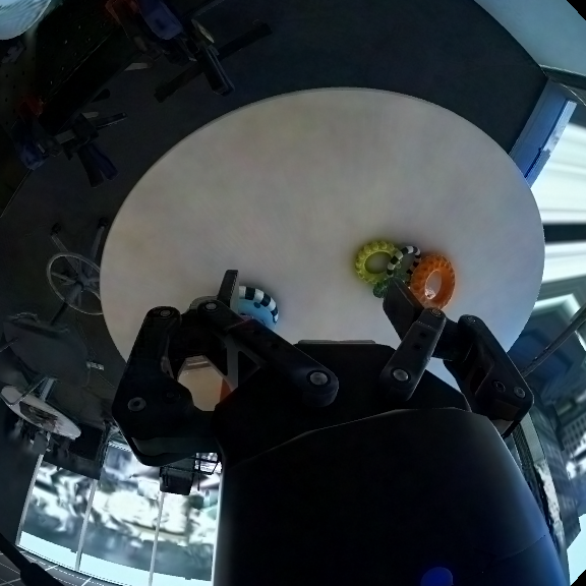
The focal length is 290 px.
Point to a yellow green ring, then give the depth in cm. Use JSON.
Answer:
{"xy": [375, 246], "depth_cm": 37.1}

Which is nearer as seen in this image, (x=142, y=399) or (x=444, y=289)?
(x=142, y=399)

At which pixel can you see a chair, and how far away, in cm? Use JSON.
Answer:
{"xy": [49, 352], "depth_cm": 108.8}

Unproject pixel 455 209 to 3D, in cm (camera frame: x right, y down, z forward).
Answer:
(22.4, -11.3, 34.5)

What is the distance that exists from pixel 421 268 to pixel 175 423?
37.8 cm

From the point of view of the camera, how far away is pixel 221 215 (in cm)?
34.6

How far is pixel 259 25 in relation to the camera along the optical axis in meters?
0.76

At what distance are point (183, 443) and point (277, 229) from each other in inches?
12.52

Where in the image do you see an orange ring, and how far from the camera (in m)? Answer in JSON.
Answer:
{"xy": [430, 268], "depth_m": 0.374}

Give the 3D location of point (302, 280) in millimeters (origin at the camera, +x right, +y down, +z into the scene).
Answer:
(14, -18, 421)

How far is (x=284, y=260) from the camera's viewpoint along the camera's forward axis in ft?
1.30

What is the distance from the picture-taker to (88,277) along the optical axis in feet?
4.82

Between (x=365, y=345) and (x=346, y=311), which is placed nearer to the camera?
(x=365, y=345)

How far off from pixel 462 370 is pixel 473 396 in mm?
36

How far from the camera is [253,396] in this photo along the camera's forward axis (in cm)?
7.9

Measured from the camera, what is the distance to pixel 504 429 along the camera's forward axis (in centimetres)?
8.0

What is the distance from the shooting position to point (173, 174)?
0.30 m

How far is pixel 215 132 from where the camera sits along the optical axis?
277mm

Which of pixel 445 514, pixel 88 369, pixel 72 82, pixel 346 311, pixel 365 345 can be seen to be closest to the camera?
pixel 445 514

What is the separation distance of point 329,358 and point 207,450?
0.05 metres
